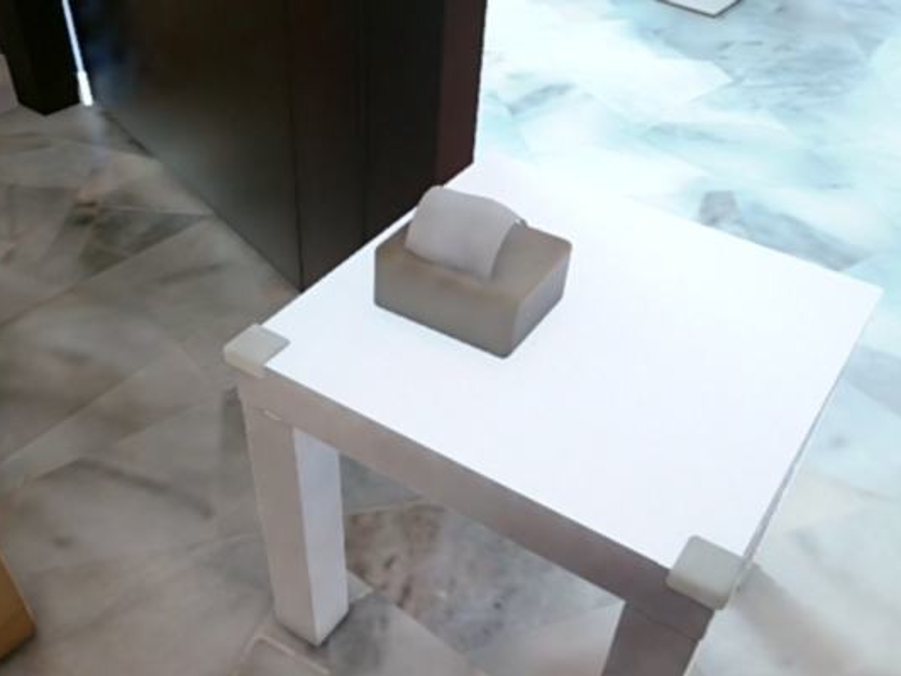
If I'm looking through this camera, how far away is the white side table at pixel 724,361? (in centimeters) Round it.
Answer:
about 62 cm
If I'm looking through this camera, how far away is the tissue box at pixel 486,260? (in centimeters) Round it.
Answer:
about 59 cm
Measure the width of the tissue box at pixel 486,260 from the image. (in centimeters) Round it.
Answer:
about 13 cm
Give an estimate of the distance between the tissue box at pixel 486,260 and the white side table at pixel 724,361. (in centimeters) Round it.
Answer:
about 18 cm
